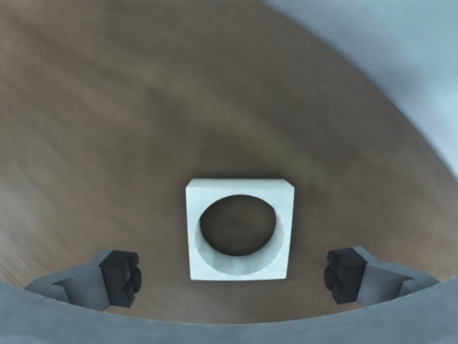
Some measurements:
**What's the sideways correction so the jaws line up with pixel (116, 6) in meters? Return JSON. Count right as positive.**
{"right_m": -0.068}

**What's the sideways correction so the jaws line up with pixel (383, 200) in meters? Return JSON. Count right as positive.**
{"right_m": 0.093}

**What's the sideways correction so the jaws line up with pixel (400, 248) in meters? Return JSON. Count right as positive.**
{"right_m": 0.118}

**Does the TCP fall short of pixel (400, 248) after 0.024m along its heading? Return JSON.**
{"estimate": true}

